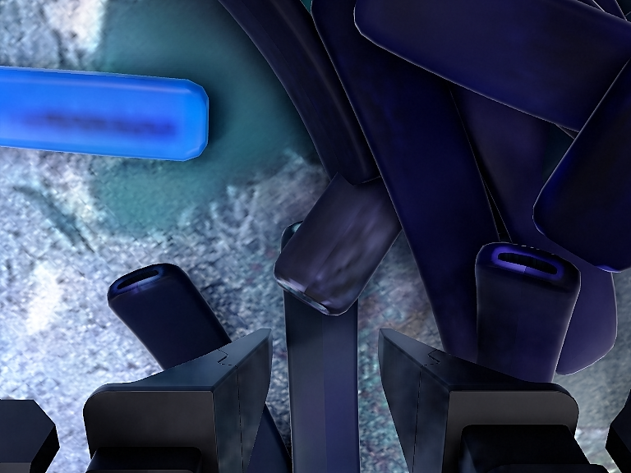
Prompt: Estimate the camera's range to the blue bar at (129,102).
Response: 6.6 inches

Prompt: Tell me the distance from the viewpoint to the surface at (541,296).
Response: 5.7 inches

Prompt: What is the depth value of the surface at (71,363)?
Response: 8.3 inches

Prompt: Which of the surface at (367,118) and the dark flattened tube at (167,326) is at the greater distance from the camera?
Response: the dark flattened tube at (167,326)

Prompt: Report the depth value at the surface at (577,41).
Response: 4.8 inches

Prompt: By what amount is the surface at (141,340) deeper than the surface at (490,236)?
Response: 1.0 inches

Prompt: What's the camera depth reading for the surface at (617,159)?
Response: 4.7 inches

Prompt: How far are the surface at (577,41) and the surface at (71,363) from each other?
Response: 7.5 inches

